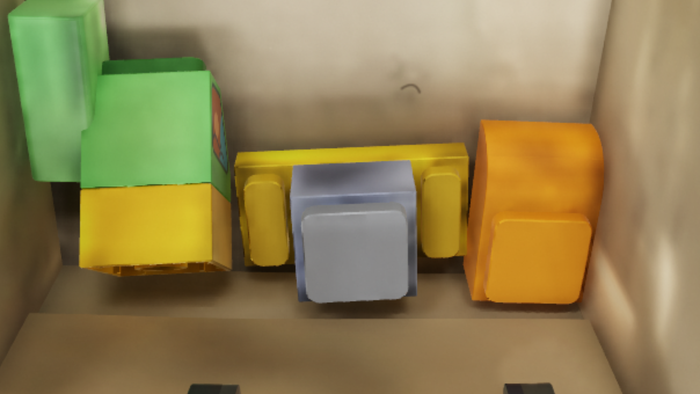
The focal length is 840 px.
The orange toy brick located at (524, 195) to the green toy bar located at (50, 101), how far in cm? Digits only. 12.2
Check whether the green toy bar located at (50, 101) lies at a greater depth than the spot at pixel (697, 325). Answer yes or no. yes
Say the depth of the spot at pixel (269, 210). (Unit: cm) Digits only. 22.8
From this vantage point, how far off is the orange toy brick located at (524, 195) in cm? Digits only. 22.2
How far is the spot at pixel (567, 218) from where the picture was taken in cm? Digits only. 22.2
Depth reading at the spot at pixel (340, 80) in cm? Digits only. 22.8
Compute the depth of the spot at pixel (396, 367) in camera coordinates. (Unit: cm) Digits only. 20.7
